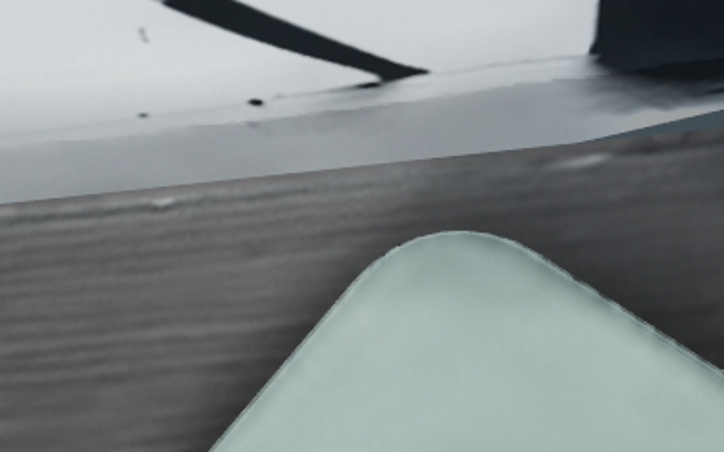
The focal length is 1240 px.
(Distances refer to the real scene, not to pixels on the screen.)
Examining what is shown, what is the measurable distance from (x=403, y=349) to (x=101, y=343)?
0.246 ft

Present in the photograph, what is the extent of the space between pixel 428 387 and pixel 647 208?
73 mm

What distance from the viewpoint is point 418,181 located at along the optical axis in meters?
0.250

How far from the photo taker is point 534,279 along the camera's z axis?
0.199 metres

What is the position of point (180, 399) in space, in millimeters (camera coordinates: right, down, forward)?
(-35, 33, 235)

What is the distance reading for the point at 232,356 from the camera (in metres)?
0.238

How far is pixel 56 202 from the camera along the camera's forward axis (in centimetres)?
25.8

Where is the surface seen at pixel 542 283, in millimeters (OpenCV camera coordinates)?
(28, 9, 198)

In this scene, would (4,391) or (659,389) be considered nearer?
(659,389)

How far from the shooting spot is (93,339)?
24.3 cm

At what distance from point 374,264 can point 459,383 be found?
31 mm

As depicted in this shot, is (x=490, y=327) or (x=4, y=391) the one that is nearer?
(x=490, y=327)

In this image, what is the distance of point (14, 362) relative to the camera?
0.795 ft

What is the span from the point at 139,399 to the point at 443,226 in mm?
68

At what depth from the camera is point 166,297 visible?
0.804 ft

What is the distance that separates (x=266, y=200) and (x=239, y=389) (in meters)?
0.041

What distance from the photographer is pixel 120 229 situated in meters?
0.253

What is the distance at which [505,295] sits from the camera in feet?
0.649

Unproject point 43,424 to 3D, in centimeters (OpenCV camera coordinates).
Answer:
(-6.2, 3.9, 23.6)

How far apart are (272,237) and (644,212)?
71 mm
